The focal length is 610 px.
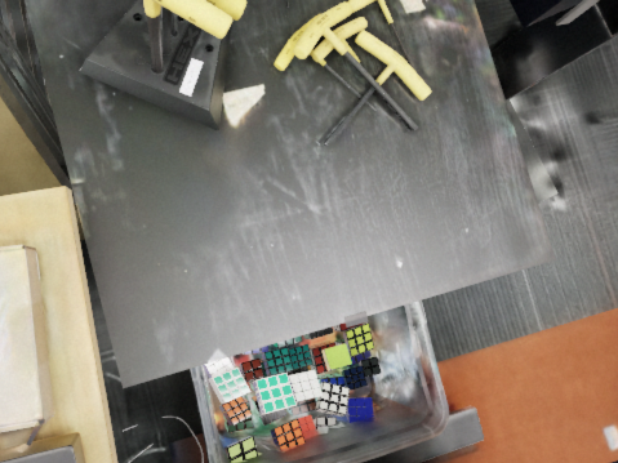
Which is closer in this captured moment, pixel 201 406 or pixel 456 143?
pixel 456 143

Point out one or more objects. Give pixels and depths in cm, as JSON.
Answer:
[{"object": "medium yellow hex key", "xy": [395, 63], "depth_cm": 68.9}]

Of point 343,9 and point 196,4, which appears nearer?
point 196,4

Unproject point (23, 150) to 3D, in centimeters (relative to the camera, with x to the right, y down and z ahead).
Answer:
(-42.0, -12.0, 87.7)

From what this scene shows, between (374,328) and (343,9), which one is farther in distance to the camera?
(374,328)

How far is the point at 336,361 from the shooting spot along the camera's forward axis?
119.5 cm

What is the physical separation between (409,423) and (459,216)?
612 mm

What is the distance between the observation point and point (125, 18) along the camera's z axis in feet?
1.98

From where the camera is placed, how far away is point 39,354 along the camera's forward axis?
0.53m

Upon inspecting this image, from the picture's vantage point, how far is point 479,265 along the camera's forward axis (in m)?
0.70

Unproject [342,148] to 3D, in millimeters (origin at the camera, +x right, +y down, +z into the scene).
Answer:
(37, -91, 678)

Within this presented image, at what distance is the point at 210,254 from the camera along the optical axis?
24.87 inches

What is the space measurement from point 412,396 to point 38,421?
2.805 ft

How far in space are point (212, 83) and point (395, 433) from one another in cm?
79.7

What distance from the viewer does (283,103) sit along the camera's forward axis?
66.9 cm

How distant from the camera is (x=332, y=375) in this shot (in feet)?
4.44

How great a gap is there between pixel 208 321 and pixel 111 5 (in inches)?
13.81

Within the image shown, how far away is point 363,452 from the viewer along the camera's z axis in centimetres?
110.7
